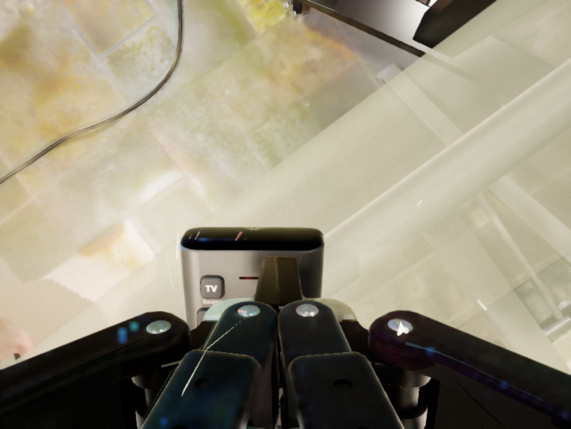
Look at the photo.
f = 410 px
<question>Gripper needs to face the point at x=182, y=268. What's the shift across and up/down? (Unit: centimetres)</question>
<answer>left 3.4 / up 0.2</answer>
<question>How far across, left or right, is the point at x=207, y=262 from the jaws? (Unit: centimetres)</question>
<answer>left 2.5</answer>
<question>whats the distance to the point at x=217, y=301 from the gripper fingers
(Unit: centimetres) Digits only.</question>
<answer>2.4</answer>
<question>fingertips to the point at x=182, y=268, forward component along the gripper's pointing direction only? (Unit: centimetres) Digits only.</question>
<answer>1.0</answer>
